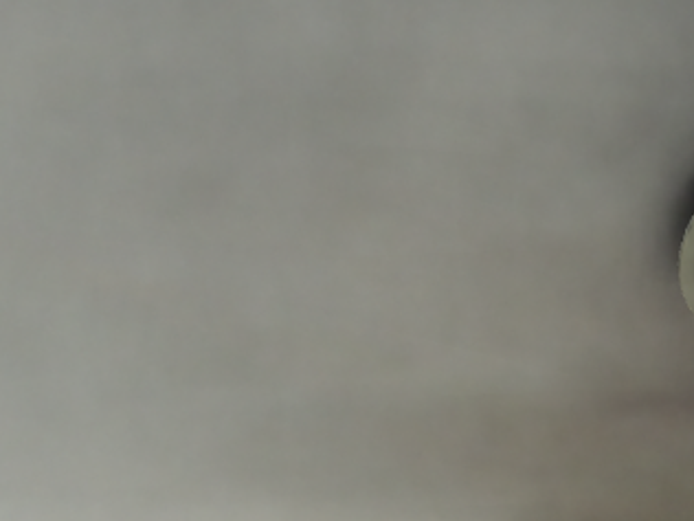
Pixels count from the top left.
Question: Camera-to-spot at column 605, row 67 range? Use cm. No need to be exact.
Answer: 14

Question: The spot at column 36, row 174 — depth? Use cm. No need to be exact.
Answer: 15

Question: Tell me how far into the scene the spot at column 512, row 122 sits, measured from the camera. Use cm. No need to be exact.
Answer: 15

